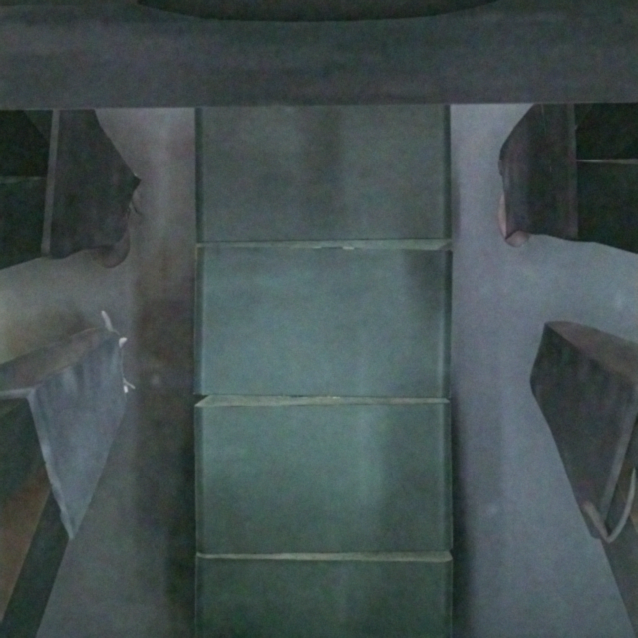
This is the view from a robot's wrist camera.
Is the robot's tool lined up with the point at x=556, y=272, allowing 3 centimeters of error?
A: No
B: Yes
A
In the image, to point at the point at x=166, y=119, up or down for the end effector?
A: up
B: down
A
What's the sideways correction so the jaws line up with the point at x=166, y=119?
A: 3 centimeters right
B: 3 centimeters left
B
From where this photo was taken, how far away is the point at x=616, y=262?
A: 21 centimeters
B: 13 centimeters
C: 33 centimeters
B
How far forward is the point at x=556, y=272, measured from the fingertips along where the gripper points? I need it in centimetres. No need to be exact.
3 centimeters
How much reach is still needed along the approach axis to get level with the point at x=166, y=119?
A: 4 centimeters
B: 9 centimeters
A
which way to nudge the arm for the point at x=616, y=262, left or right
A: left
B: right
B
